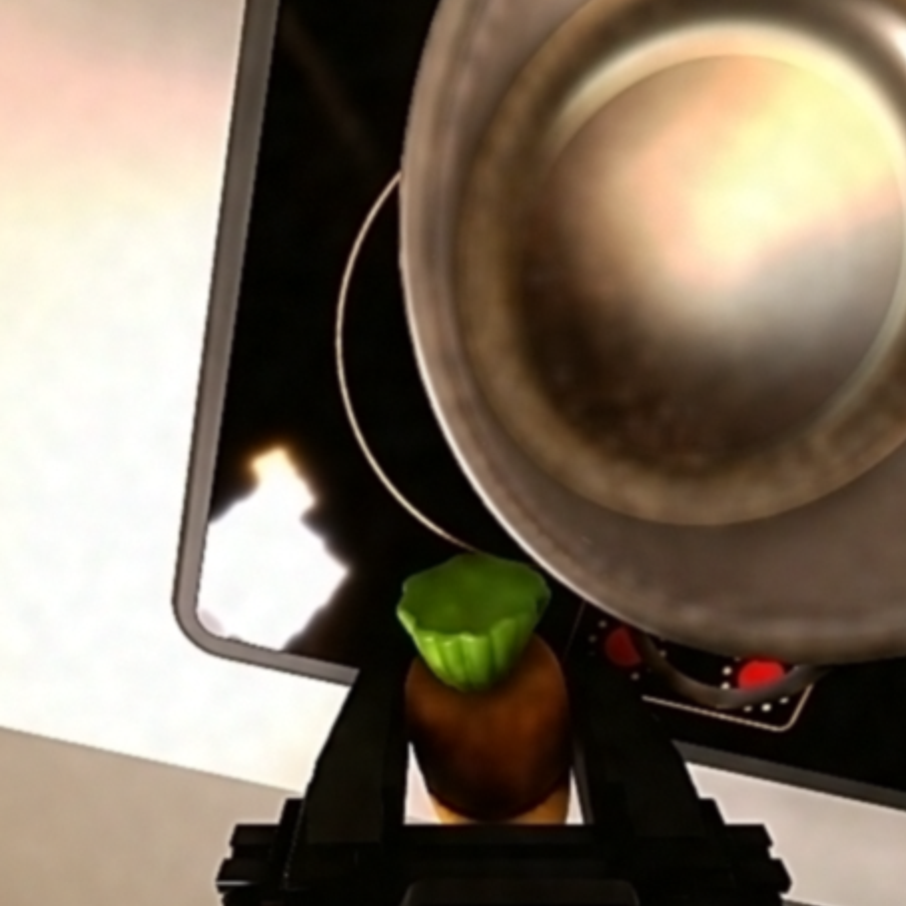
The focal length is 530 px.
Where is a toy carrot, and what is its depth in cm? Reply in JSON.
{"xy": [479, 629], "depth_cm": 10.0}
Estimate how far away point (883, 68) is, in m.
0.10
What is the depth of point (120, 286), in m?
0.12
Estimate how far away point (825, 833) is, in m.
0.16
